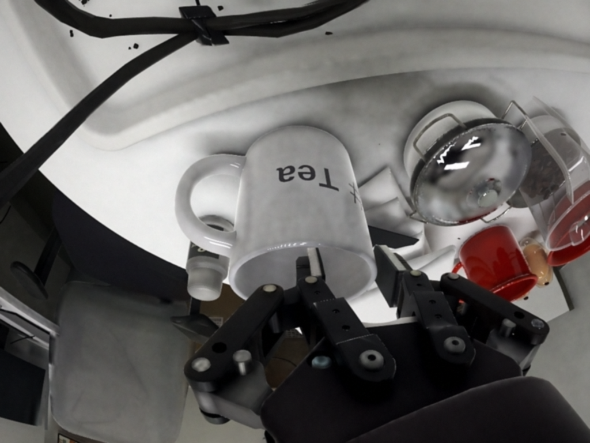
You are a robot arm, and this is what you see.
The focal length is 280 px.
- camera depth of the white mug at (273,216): 131 mm
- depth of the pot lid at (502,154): 134 mm
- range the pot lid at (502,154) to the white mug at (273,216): 141 mm
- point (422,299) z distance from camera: 95 mm
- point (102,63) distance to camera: 124 mm
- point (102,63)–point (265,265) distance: 174 mm
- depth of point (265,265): 190 mm
